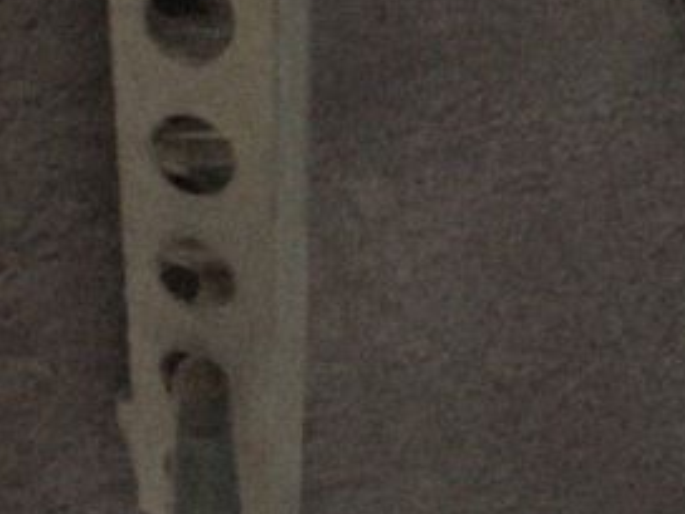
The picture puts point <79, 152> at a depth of 0.19 meters.
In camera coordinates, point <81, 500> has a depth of 0.22 meters.
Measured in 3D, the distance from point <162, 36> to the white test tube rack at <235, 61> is 0.05 meters.
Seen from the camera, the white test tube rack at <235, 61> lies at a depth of 0.13 meters.
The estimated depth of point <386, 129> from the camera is 0.20 meters.
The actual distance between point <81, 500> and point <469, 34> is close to 0.15 meters.
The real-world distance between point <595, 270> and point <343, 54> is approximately 0.08 meters.
